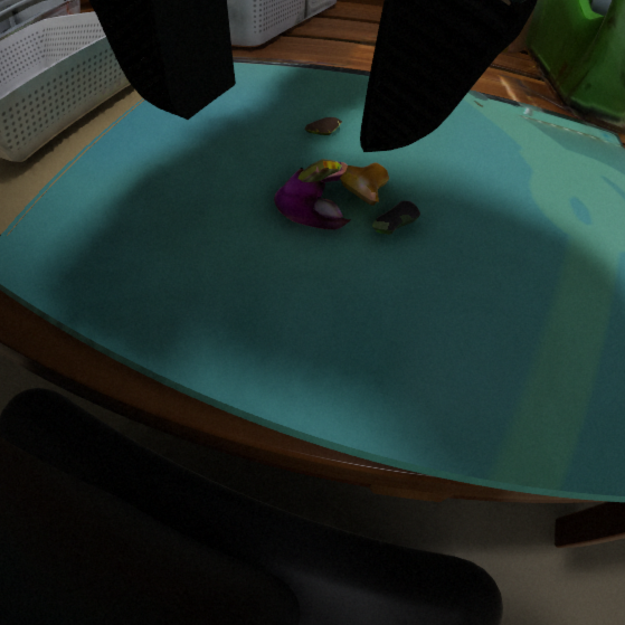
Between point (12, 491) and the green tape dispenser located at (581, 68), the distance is 35 centimeters.
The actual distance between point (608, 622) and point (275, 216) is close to 66 centimeters.
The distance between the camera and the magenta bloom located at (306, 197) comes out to 13 centimeters.
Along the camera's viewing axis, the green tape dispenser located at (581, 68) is 19 centimeters out.
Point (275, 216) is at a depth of 14 centimeters.
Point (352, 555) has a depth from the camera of 25 centimeters.
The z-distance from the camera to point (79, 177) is 16 centimeters.
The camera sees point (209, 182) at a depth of 15 centimeters.
